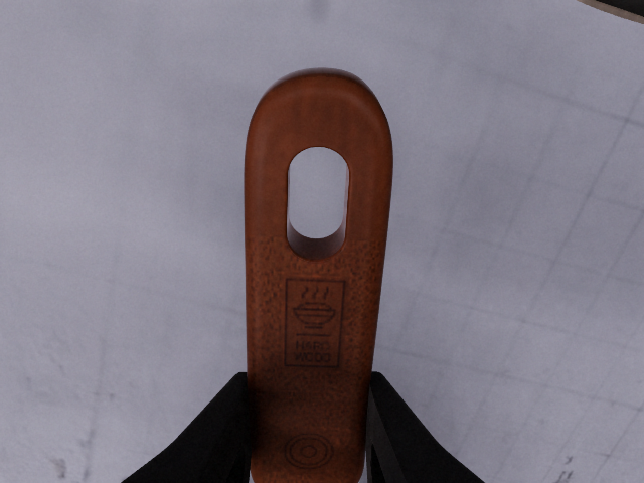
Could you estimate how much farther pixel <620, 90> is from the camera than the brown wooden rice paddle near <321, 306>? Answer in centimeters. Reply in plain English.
Around 5.3 centimetres deeper.

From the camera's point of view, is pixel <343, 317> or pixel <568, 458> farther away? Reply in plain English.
The farther one is pixel <568, 458>.

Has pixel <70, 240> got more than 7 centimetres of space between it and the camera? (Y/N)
Y

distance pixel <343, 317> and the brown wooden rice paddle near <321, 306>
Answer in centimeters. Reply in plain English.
~0.5 centimetres

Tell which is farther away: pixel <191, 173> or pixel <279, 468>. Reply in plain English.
Pixel <191, 173> is more distant.

